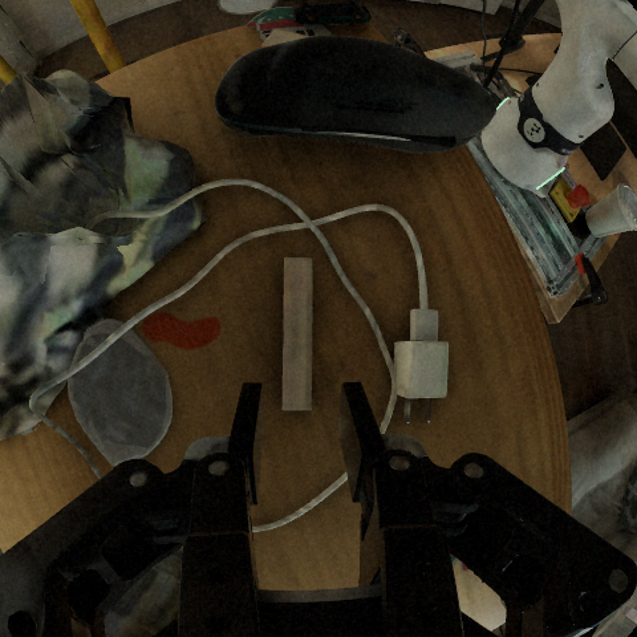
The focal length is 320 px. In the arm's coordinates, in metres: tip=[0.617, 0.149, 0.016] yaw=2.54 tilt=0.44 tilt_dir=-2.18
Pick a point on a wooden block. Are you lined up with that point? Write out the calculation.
Wooden block: pixel (292, 323)
Where the gripper would land: (297, 392)
Offset right in the picture ≈ -0.003 m
Offset up in the picture ≈ 0.033 m
Picture right, in the arm's axes = (cos(yaw), sin(yaw)) = (cos(2.54), sin(2.54)) = (-0.824, 0.566)
Picture up, in the arm's axes = (-sin(yaw), cos(yaw)) = (-0.566, -0.824)
Move = offset right * picture right + offset up * picture up = -0.003 * (-0.824, 0.566) + 0.033 * (-0.566, -0.824) = (-0.016, -0.029) m
New position = tip + move = (0.617, 0.149) + (-0.016, -0.029) = (0.601, 0.120) m
Distance to move = sqrt((-0.016)^2 + (-0.029)^2) = 0.033 m
Lined up (within 0.02 m)? 0.033 >= 0.02, so no
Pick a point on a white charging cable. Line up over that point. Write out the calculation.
White charging cable: pixel (425, 332)
Where the gripper would land: (297, 392)
Offset right in the picture ≈ 0.067 m
Offset up in the picture ≈ 0.028 m
Picture right, in the arm's axes = (cos(yaw), sin(yaw)) = (cos(2.54), sin(2.54)) = (-0.824, 0.566)
Picture up, in the arm's axes = (-sin(yaw), cos(yaw)) = (-0.566, -0.824)
Move = offset right * picture right + offset up * picture up = 0.067 * (-0.824, 0.566) + 0.028 * (-0.566, -0.824) = (-0.071, 0.015) m
New position = tip + move = (0.617, 0.149) + (-0.071, 0.015) = (0.546, 0.164) m
Distance to move = sqrt((-0.071)^2 + 0.015^2) = 0.073 m
Lined up to begin with (within 0.02 m)? 0.073 >= 0.02, so no
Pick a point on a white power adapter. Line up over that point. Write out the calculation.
White power adapter: pixel (420, 358)
Where the gripper would land: (297, 392)
Offset right in the picture ≈ 0.061 m
Offset up in the picture ≈ 0.014 m
Picture right, in the arm's axes = (cos(yaw), sin(yaw)) = (cos(2.54), sin(2.54)) = (-0.824, 0.566)
Picture up, in the arm's axes = (-sin(yaw), cos(yaw)) = (-0.566, -0.824)
Move = offset right * picture right + offset up * picture up = 0.061 * (-0.824, 0.566) + 0.014 * (-0.566, -0.824) = (-0.058, 0.023) m
New position = tip + move = (0.617, 0.149) + (-0.058, 0.023) = (0.559, 0.172) m
Distance to move = sqrt((-0.058)^2 + 0.023^2) = 0.062 m
Lined up to begin with (within 0.02 m)? 0.062 >= 0.02, so no
